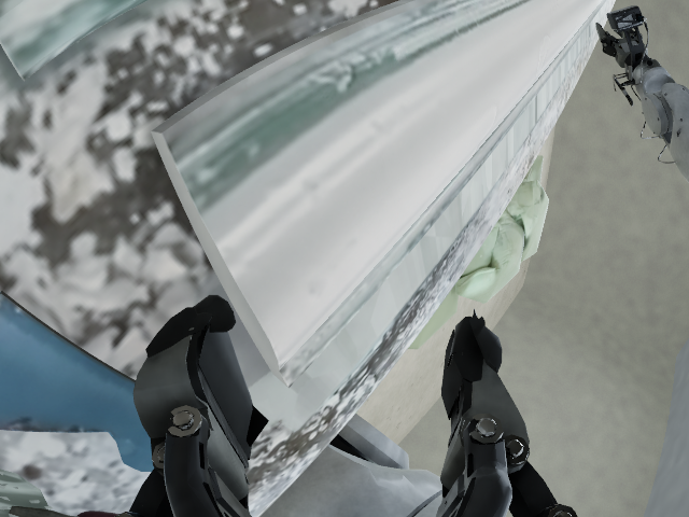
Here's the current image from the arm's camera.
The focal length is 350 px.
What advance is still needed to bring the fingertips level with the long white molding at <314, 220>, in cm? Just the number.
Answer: 1.7
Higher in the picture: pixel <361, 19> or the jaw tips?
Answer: pixel <361, 19>
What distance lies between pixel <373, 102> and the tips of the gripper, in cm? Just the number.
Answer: 8.7
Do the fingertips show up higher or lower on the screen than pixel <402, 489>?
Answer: higher
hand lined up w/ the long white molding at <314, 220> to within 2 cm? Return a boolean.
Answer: false
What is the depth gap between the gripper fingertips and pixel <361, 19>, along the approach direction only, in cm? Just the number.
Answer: 5.4
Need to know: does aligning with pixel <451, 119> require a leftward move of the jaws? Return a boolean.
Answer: false
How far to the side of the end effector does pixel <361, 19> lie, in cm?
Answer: 0.7 to the right
